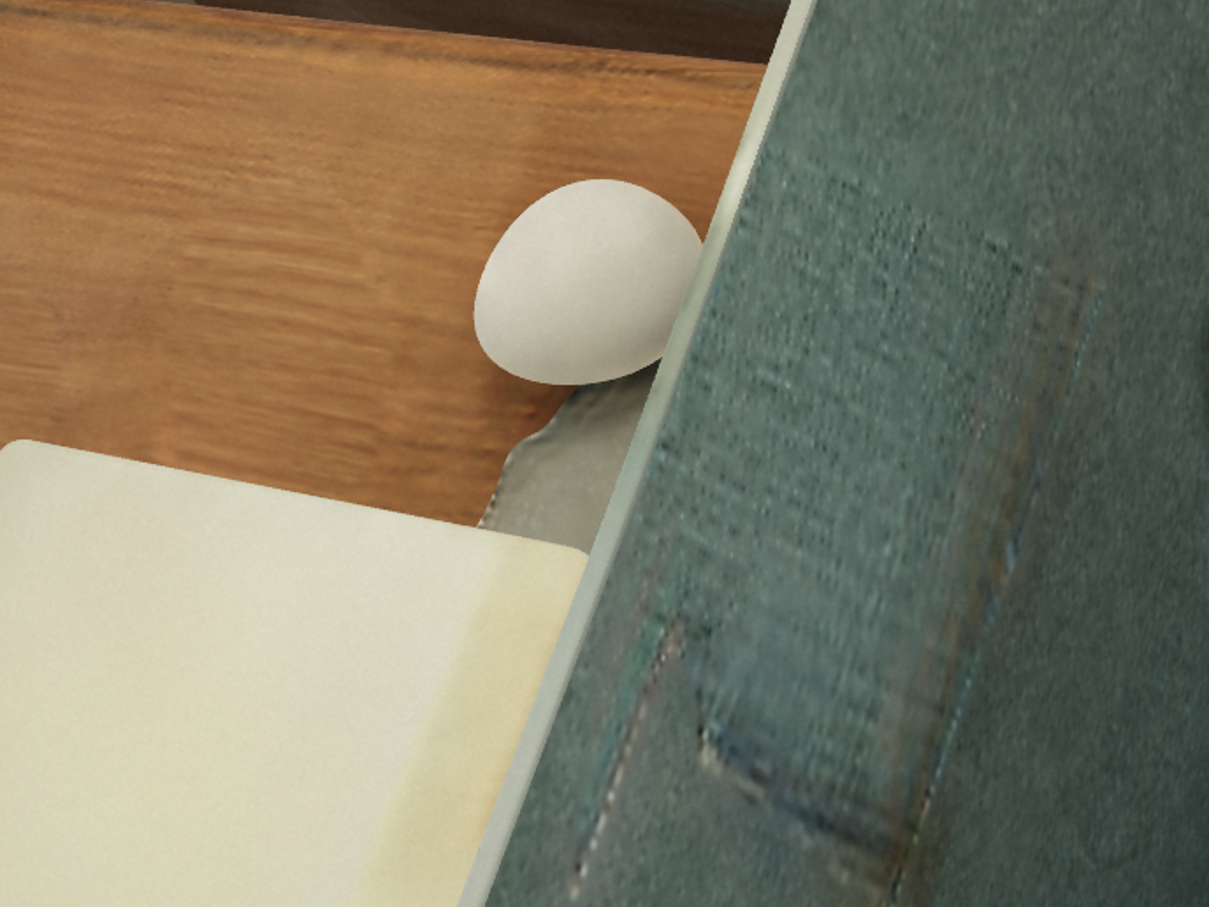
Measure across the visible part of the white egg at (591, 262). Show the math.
True span ≈ 4.9 cm
Edge pixels: (548, 382), (621, 181)
Span in pixels = √((621 − 548)² + (382 − 181)²) = 214 px
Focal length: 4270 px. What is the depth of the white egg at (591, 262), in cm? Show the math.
Distance from the camera = focal length × true span / span in pixels = 4270 × 4.9 / 214 = 97.8 cm
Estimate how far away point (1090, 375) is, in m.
0.961
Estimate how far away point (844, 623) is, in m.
0.884
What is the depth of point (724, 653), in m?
0.848
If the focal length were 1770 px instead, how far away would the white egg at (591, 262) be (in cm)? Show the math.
Distance from the camera = focal length × true span / span in pixels = 1770 × 4.9 / 214 = 40.5 cm
